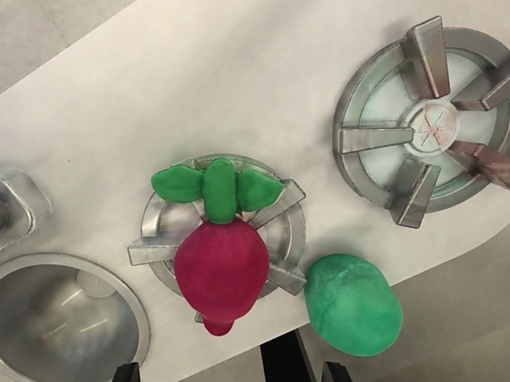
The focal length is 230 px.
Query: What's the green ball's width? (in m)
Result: 0.061 metres
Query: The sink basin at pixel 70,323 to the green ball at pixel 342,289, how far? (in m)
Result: 0.303 metres
